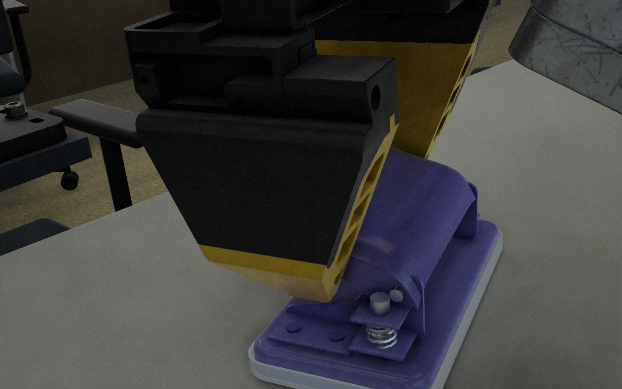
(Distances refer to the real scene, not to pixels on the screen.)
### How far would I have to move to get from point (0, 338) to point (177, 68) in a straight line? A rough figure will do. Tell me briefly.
13 cm

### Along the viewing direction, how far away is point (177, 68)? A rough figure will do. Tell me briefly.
Close to 18 cm.

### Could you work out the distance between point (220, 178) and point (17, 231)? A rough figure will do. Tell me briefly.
About 111 cm apart.

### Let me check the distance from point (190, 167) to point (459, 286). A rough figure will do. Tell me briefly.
Best guess: 10 cm.

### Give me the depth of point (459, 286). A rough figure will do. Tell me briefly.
I'd estimate 23 cm.

